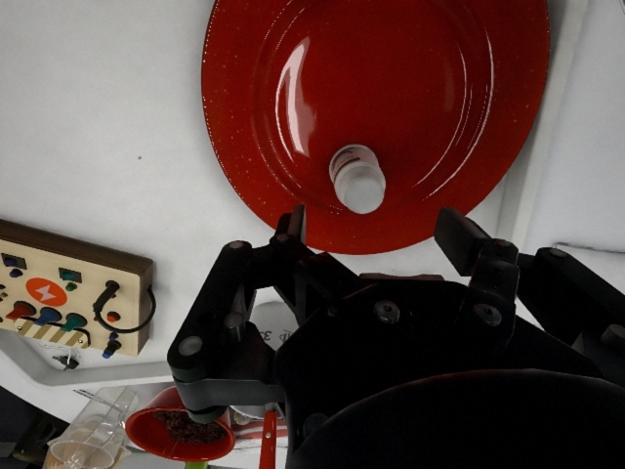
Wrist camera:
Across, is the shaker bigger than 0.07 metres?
no
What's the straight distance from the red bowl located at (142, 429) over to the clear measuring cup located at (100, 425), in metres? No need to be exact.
I get 0.09 metres.
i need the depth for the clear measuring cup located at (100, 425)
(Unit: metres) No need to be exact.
About 0.36 metres.
